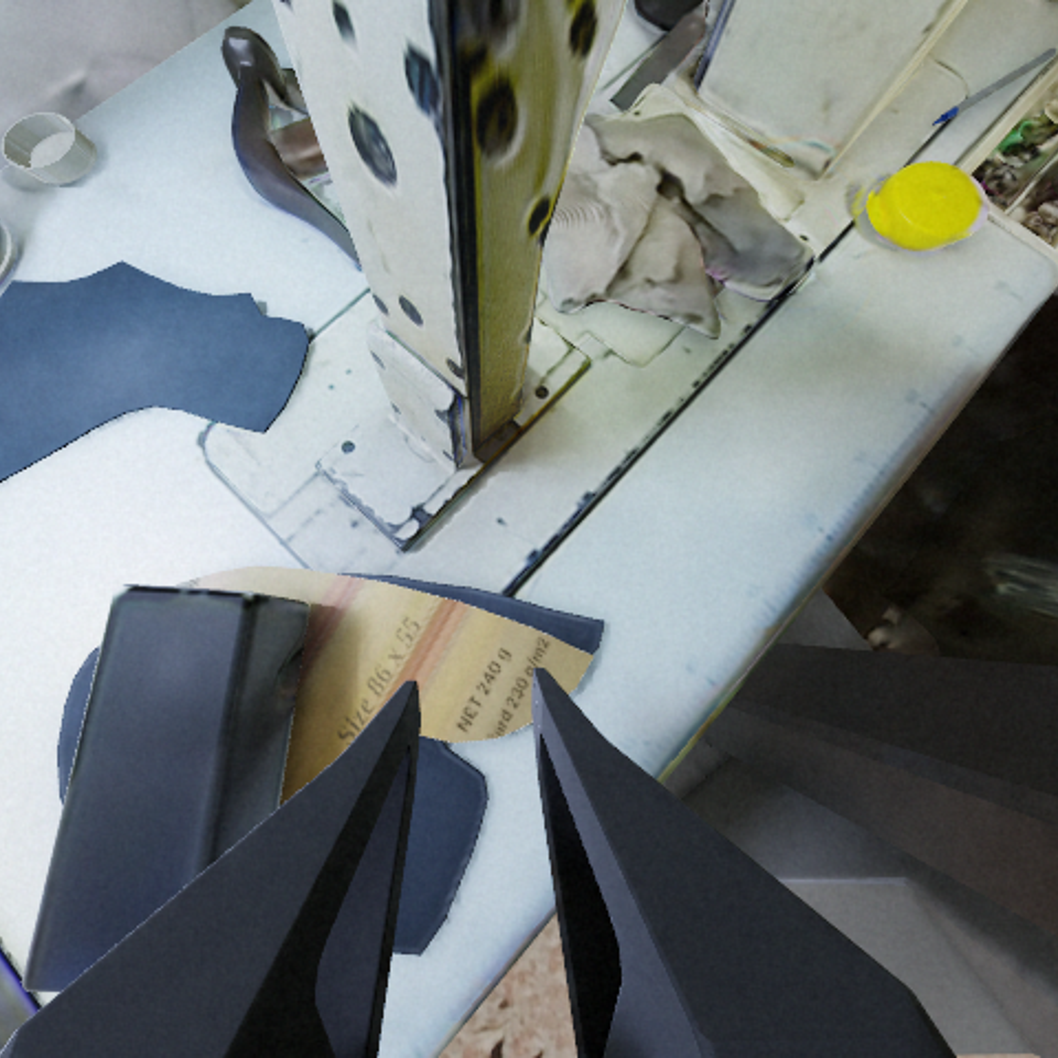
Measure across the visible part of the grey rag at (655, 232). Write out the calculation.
True span ≈ 12.3 cm
Edges: (564, 312), (731, 166)
Apparent span = √((731 − 564)² + (312 − 166)²) = 222 px
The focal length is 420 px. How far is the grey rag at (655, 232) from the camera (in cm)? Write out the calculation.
Distance from the camera = focal length × true span / apparent span = 420 × 12.3 / 222 = 23.3 cm
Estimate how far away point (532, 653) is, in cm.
19.5
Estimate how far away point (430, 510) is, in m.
0.205
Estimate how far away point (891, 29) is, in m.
0.196
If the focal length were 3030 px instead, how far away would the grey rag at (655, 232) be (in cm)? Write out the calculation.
Distance from the camera = focal length × true span / apparent span = 3030 × 12.3 / 222 = 167.9 cm
